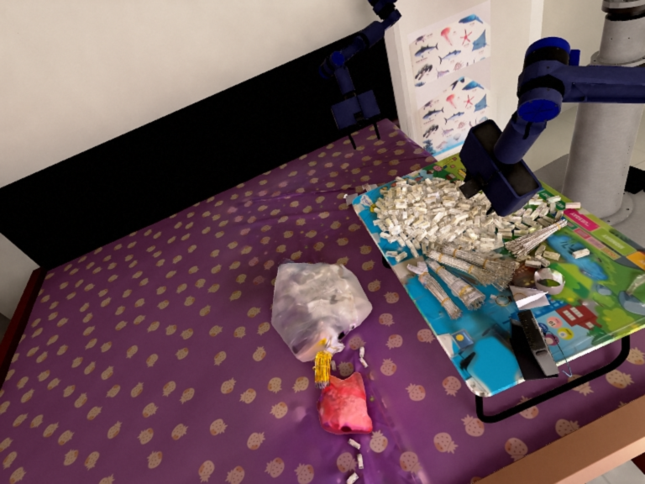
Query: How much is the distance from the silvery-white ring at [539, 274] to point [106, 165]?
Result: approximately 5.7 feet
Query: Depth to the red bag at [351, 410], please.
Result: approximately 2.8 feet
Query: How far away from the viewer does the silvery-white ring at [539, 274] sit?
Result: approximately 2.3 feet
